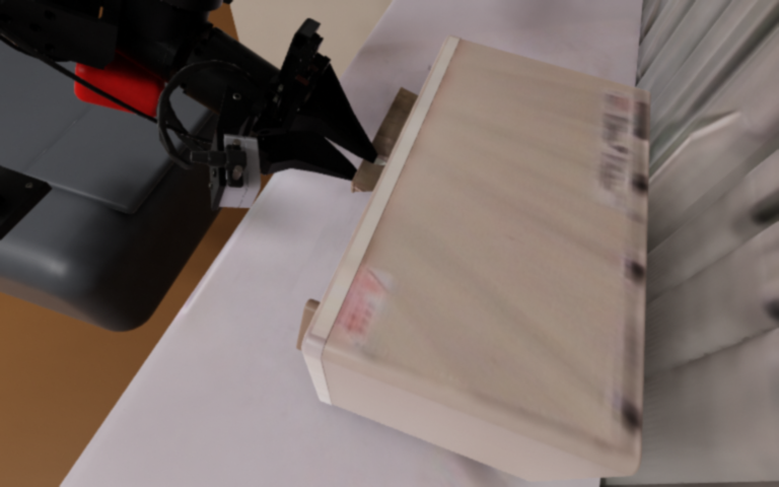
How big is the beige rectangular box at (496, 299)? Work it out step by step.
Physical size ≈ 36.7 cm
Opposite edges: (453, 451), (563, 67)
Size in the image = √((563 − 453)² + (451 − 67)²) = 399 px
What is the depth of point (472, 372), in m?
0.26
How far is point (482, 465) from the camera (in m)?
0.42
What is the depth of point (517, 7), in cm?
84.4
